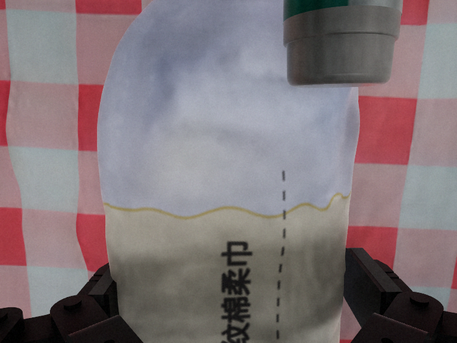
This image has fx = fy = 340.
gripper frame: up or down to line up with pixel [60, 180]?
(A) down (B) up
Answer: B
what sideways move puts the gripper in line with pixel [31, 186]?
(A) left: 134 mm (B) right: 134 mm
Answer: A
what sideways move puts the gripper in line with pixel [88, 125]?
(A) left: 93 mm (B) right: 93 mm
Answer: A
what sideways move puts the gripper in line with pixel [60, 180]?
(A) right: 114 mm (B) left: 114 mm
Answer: B
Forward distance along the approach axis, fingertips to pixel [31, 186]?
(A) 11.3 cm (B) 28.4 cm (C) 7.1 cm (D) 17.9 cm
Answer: C
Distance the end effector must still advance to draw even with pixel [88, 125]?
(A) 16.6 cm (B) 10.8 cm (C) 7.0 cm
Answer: C
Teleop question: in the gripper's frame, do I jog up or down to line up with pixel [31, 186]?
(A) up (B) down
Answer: A
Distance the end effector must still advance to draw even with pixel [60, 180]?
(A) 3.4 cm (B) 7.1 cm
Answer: B
